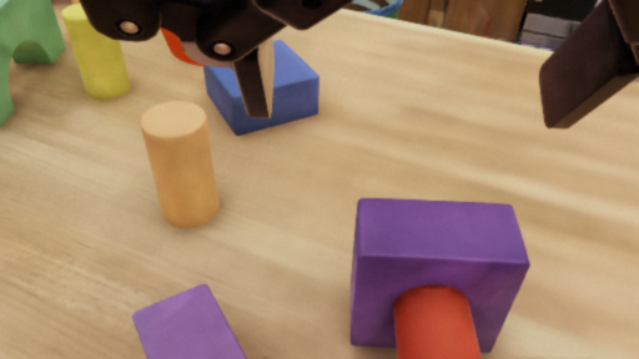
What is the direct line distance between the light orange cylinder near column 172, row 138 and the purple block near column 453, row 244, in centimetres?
16.2 centimetres.
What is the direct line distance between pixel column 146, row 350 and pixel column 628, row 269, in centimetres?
28.7 centimetres.
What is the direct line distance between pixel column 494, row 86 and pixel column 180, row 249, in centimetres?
33.2 centimetres.
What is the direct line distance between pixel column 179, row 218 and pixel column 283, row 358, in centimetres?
11.7 centimetres.
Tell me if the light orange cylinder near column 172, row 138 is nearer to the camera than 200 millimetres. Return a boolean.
False
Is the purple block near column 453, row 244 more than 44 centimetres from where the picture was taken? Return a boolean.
False
